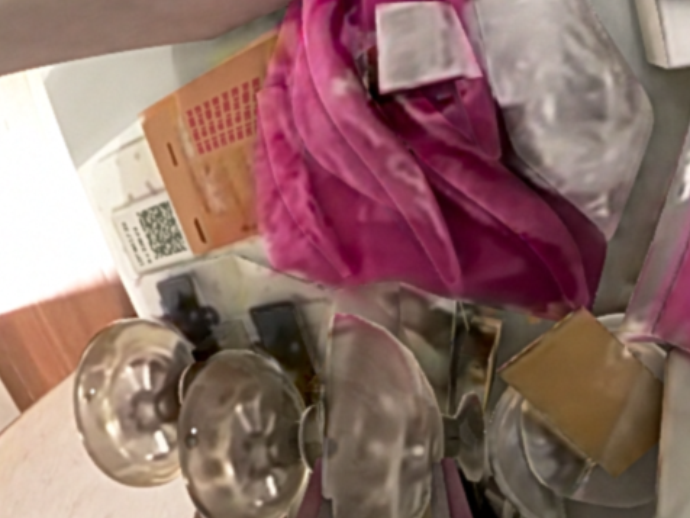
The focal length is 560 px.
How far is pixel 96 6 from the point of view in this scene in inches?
5.47

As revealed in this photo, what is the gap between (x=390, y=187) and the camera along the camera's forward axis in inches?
8.54

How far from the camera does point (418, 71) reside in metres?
0.184

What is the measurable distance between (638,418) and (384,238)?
13.6 centimetres

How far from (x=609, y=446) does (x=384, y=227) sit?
0.449ft

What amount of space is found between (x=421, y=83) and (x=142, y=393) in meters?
0.203

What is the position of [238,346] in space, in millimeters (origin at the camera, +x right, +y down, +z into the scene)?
(-63, 50, 319)

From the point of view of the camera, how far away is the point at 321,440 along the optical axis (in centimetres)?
26.6

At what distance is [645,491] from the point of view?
20.8 cm

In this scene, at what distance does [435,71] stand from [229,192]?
5.90 inches

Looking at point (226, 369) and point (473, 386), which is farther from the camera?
point (226, 369)

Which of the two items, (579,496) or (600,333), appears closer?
(600,333)

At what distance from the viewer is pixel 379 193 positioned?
0.241m

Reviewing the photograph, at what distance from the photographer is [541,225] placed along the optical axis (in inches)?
7.66

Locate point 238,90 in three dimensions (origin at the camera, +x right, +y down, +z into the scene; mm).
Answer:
(-54, -85, 270)

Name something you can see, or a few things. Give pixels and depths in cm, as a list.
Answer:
- magenta cloth (393, 9): 17.9 cm
- long pink strip (687, 245): 15.8 cm
- smoky goblet (390, 444): 16.3 cm

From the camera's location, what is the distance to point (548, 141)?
0.639 feet

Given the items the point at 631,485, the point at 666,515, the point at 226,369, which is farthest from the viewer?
the point at 226,369
